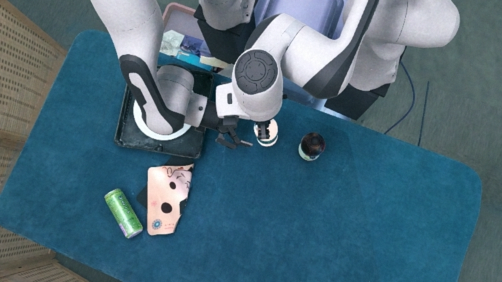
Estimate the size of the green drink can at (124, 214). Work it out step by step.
Physical size ≈ 15.0 cm
Endpoints: (111, 191), (135, 234)
Size in the image = √((135 − 111)² + (234 − 191)²) = 49 px
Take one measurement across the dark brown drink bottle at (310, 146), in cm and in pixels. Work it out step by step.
Physical size ≈ 6.4 cm
Endpoints: (300, 141), (322, 152)
Size in the image = √((322 − 300)² + (152 − 141)²) = 25 px
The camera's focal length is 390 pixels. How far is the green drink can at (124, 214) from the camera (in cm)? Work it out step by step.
Depth = focal length × physical size ÷ size in the image = 390 × 15.0 ÷ 49 = 119.4 cm
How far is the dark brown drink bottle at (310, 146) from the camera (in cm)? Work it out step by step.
Depth = focal length × physical size ÷ size in the image = 390 × 6.4 ÷ 25 = 99.8 cm
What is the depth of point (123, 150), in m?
1.239
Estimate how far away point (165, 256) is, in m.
1.178
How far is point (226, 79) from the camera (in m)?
1.255
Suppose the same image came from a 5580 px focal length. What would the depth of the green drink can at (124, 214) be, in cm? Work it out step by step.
Depth = focal length × physical size ÷ size in the image = 5580 × 15.0 ÷ 49 = 1708.2 cm
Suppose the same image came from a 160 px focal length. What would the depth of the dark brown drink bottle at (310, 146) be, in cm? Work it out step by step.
Depth = focal length × physical size ÷ size in the image = 160 × 6.4 ÷ 25 = 41.0 cm
